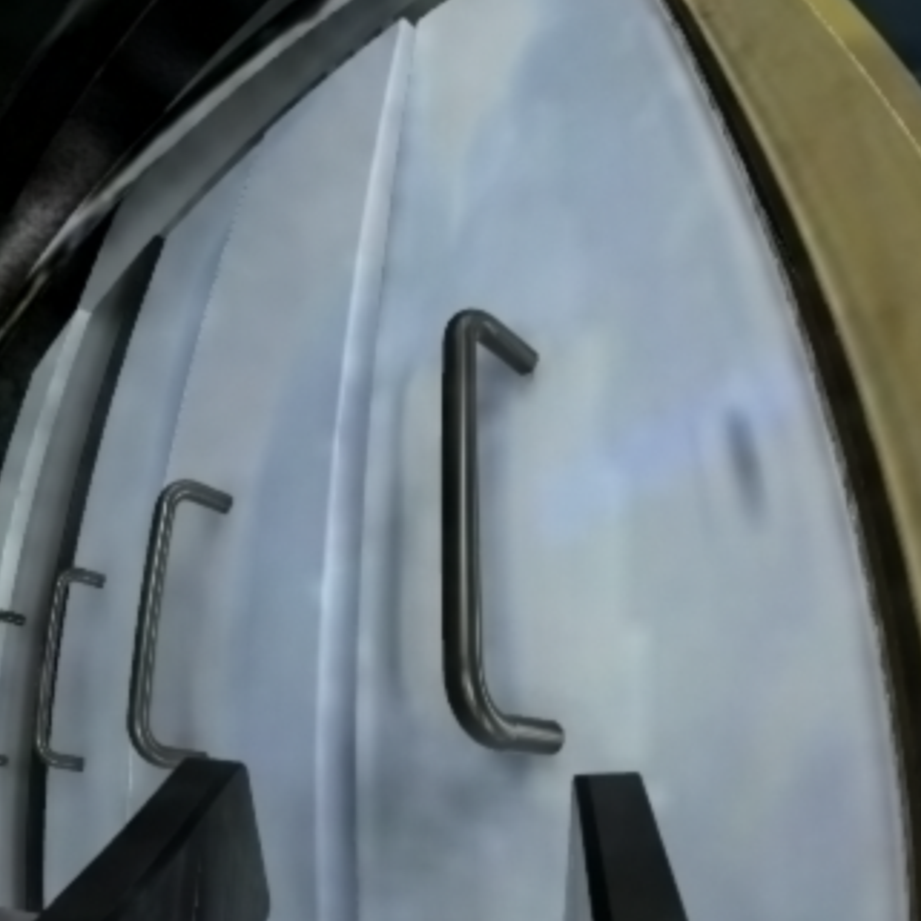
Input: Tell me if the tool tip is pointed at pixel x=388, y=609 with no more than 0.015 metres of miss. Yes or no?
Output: No.
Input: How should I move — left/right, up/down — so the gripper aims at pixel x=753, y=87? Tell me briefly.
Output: Depth aside, aligning with pixel x=753, y=87 needs a move of 0.081 metres right and 0.152 metres up.
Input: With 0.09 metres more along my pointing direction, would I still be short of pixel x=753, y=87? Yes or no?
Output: Yes.
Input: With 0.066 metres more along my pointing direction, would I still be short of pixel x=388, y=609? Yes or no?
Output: Yes.
